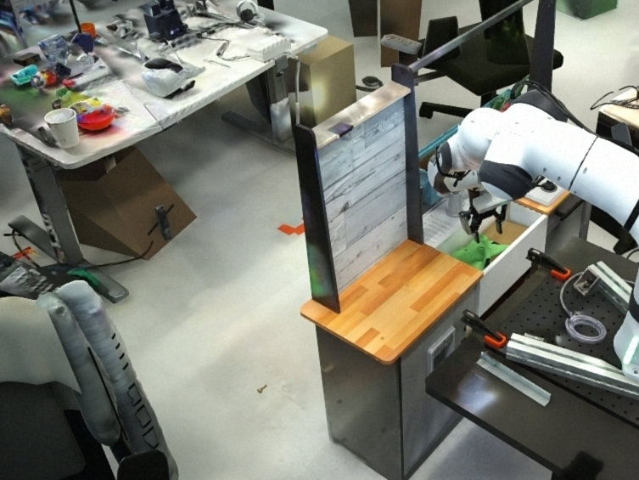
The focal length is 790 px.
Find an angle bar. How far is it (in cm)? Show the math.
Pixel: (495, 365)
Opposite edges: (480, 358), (549, 401)
Size in the image = sqrt((549 - 480)^2 + (401 - 358)^2) = 81 px
Real size: about 16.8 cm
Depth = focal length * real size / size in the image = 790 * 16.8 / 81 = 163.9 cm
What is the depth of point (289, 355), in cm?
260.7
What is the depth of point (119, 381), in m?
1.57
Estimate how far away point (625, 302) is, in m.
1.70
